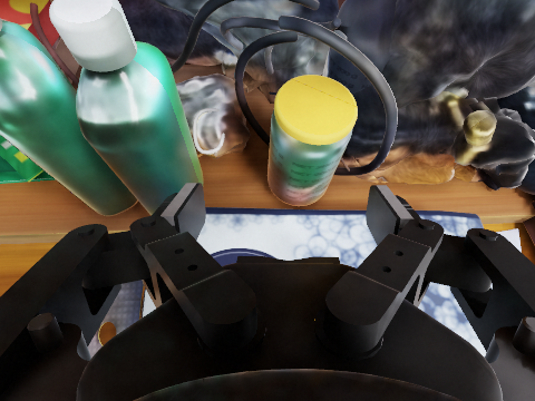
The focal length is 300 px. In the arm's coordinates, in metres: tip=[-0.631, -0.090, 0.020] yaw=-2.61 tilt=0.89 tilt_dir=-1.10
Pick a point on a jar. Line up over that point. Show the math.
Jar: at (295, 186)
Where the gripper would land: (275, 247)
Offset right in the picture ≈ 0.019 m
Offset up in the picture ≈ 0.063 m
Picture right, in the arm's axes = (cos(yaw), sin(yaw)) = (cos(-2.61), sin(-2.61)) = (-0.862, -0.507)
Picture up, in the arm's axes = (-sin(yaw), cos(yaw)) = (0.507, -0.862)
Move = offset right × picture right + offset up × picture up = 0.019 × (-0.862, -0.507) + 0.063 × (0.507, -0.862) = (0.016, -0.064) m
Goal = tip + move = (-0.631, -0.090) + (0.016, -0.064) = (-0.615, -0.154) m
Distance to move = √(0.016² + (-0.064)²) = 0.066 m
Already lined up (within 0.02 m)? 0.066 ≥ 0.02, so no
